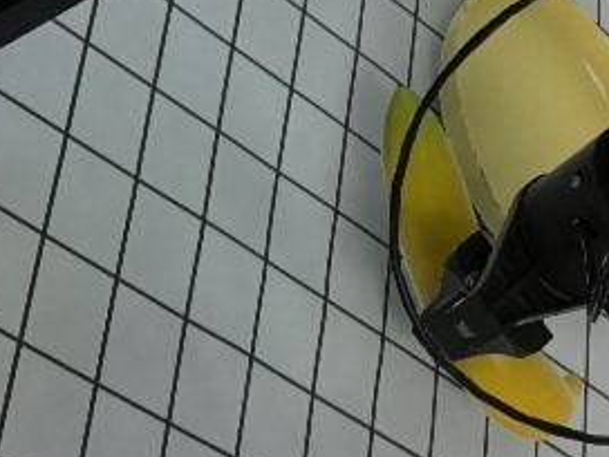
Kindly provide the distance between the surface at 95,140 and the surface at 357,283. 16.3 cm
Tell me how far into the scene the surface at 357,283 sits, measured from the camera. 83.9 cm
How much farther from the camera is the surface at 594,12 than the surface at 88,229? 36.8 cm
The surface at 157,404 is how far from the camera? 72.1 cm
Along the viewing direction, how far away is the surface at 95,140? 73.8 cm
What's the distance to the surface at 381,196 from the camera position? 87.4 cm
